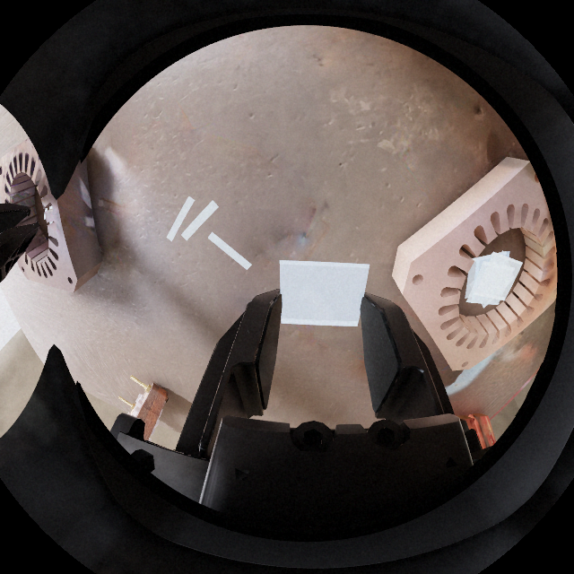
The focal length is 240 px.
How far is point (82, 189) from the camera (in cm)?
11.8
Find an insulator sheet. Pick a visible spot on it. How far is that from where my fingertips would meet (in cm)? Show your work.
Where the fingertips would meet: pixel (321, 295), depth ~ 10.7 cm
Insulator sheet: pixel (323, 300), depth ~ 10.1 cm
Forward = object depth - fingertip depth = 10.1 - 10.7 = -0.6 cm
Right of the fingertips ~ 0.0 cm
Down from the fingertips ~ 0.2 cm
Distance = sqrt(forward**2 + right**2 + down**2) = sqrt((-0.6)**2 + 0.0**2 + 0.2**2) = 0.6 cm
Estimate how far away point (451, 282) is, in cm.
11.4
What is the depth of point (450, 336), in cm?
13.7
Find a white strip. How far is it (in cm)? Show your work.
Position in the image: (228, 251)
Opposite edges: (209, 234), (249, 267)
Size in pixels = sqrt((249 - 209)**2 + (267 - 234)**2) = 52 px
Physical size ~ 3.1 cm
Depth = focal length * physical size / size in pixels = 240 * 3.1 / 52 = 14.3 cm
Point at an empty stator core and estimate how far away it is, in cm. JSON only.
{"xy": [505, 196], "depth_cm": 8.2}
